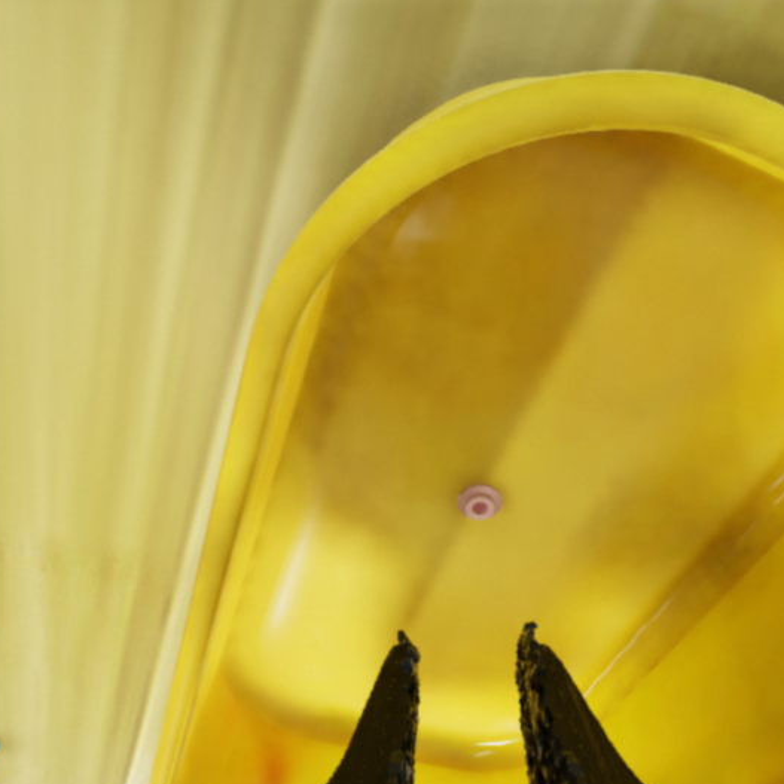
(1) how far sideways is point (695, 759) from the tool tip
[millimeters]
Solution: 62 right
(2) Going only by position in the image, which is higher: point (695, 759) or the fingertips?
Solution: the fingertips
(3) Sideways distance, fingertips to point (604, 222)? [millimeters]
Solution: 26 right
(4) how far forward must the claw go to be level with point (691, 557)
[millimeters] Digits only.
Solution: 49
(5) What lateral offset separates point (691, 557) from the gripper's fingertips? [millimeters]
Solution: 65 right
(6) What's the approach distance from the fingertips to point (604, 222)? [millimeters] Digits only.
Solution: 51
